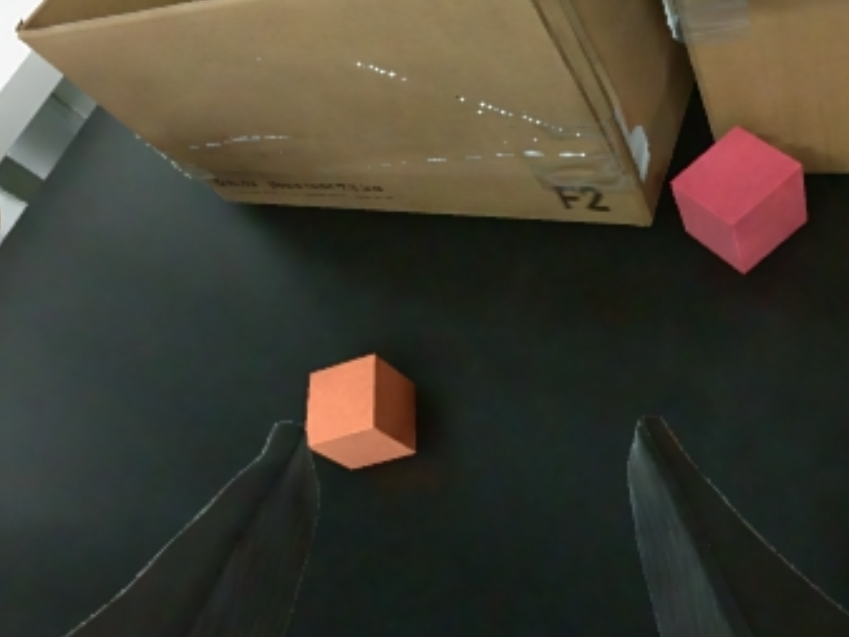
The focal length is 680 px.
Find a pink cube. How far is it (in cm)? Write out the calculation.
Position in the image: (739, 187)
Edge pixels: (695, 238), (790, 156)
Size in pixels = sqrt((790 - 695)^2 + (238 - 156)^2) = 125 px
True size ≈ 5.2 cm
Depth = focal length * true size / size in pixels = 680 * 5.2 / 125 = 28.3 cm
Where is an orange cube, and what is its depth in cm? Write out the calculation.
Position in the image: (366, 421)
Edge pixels: (307, 411), (415, 411)
Size in pixels = 415 - 307 = 108 px
True size ≈ 4.8 cm
Depth = focal length * true size / size in pixels = 680 * 4.8 / 108 = 30.2 cm
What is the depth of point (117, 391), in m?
0.415
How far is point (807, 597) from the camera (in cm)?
8.8
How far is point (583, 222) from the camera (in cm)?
33.1
